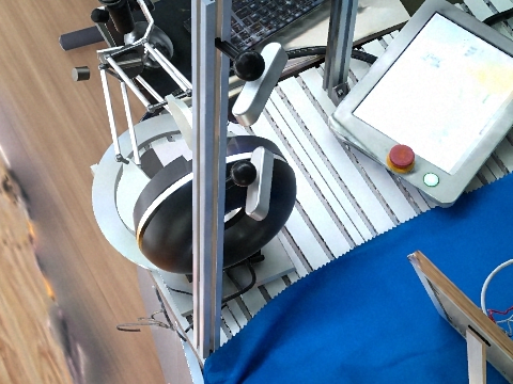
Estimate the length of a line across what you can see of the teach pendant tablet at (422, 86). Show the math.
True size ~ 24.0 cm
Edges: (380, 55), (499, 144)
Apparent size = sqrt((499 - 380)**2 + (144 - 55)**2) = 149 px
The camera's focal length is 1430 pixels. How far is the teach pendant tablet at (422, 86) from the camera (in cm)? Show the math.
Distance = focal length * true size / apparent size = 1430 * 24.0 / 149 = 230.3 cm
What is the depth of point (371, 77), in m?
2.297
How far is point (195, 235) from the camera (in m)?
1.824
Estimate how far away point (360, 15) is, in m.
2.424
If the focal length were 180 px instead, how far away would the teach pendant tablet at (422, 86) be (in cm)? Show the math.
Distance = focal length * true size / apparent size = 180 * 24.0 / 149 = 29.0 cm
